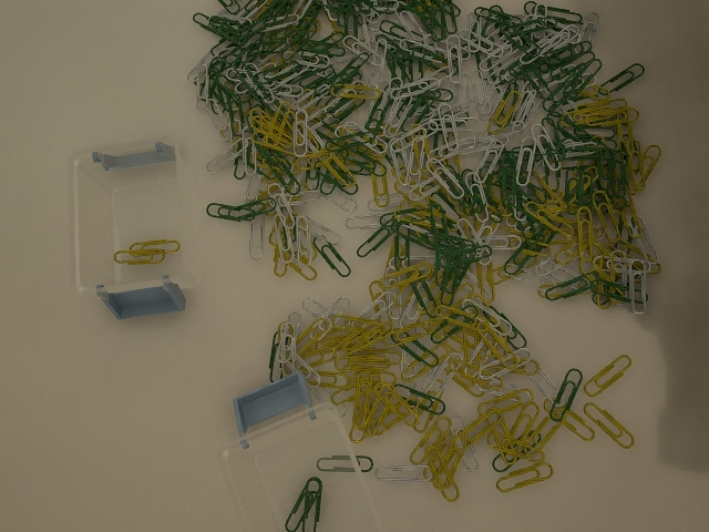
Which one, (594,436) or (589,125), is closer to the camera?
(594,436)

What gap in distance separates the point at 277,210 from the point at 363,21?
0.124 m

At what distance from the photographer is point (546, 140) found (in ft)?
1.273

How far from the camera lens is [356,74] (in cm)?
41.2

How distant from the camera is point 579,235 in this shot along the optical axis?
14.69 inches

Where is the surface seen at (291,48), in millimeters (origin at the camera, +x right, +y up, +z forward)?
(-37, 128, 421)

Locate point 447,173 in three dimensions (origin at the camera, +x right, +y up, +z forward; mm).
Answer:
(50, 50, 388)

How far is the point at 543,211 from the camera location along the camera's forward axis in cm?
38.0

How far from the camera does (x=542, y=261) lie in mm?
377

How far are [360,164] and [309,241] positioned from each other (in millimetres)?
52

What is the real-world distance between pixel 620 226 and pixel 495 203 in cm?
6.6

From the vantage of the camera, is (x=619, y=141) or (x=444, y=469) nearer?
(x=444, y=469)

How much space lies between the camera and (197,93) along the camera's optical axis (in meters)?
0.422

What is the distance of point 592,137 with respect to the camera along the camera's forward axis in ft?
1.274

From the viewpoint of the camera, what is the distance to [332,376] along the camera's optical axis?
1.226 ft

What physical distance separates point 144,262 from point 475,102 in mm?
205

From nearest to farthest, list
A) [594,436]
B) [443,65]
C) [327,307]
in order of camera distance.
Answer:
1. [594,436]
2. [327,307]
3. [443,65]
